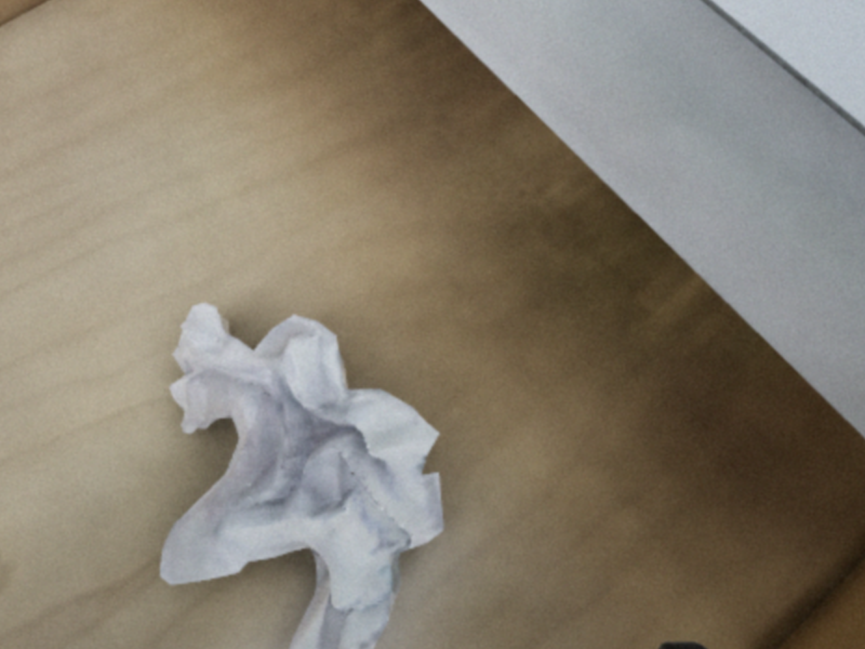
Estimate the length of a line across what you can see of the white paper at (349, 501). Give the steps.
True span ≈ 6.3 cm
Endpoints: (205, 494), (440, 506)
Apparent span = √((440 − 205)² + (506 − 494)²) = 235 px
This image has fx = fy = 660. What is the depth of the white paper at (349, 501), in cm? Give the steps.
Distance from the camera = focal length × true span / apparent span = 660 × 6.3 / 235 = 17.7 cm
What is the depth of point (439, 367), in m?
0.22
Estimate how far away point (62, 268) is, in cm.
23.0
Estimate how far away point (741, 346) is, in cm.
22.1
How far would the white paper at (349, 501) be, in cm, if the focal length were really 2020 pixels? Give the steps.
Distance from the camera = focal length × true span / apparent span = 2020 × 6.3 / 235 = 54.2 cm
